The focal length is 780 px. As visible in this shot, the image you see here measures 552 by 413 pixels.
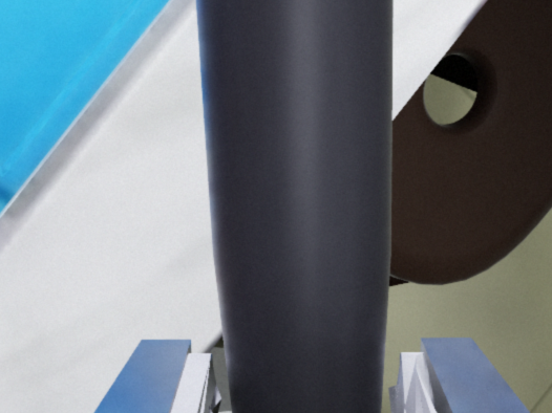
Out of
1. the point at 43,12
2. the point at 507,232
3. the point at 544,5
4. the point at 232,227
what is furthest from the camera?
the point at 507,232

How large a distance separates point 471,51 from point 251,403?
53.9 cm

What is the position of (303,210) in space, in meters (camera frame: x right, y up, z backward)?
(0.002, 0.000, -0.053)

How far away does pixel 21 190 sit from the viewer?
16.6 cm

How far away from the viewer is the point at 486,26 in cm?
55.7

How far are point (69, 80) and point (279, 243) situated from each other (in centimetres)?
12.3

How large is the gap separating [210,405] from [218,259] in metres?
0.014

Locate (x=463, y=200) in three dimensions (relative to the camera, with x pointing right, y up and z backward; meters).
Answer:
(0.141, 0.004, -0.585)

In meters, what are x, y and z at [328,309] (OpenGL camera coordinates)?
(0.004, -0.007, -0.055)

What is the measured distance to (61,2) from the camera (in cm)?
16.1

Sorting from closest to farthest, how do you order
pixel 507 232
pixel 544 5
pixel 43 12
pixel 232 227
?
pixel 232 227 < pixel 43 12 < pixel 544 5 < pixel 507 232

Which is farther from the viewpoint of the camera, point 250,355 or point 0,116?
point 0,116

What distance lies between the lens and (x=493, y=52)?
1.854 ft

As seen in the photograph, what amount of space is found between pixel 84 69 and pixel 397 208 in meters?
0.423

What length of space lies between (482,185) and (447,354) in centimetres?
54.3

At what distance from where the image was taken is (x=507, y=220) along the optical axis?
60.3 cm

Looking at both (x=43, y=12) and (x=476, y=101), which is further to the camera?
(x=476, y=101)

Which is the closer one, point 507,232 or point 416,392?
point 416,392

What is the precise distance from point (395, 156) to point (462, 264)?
0.357 ft

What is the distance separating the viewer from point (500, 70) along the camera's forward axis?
571mm

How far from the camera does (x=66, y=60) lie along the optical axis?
16.4cm

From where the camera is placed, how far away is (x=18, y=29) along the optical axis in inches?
6.26

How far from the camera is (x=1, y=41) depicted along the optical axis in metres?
0.158
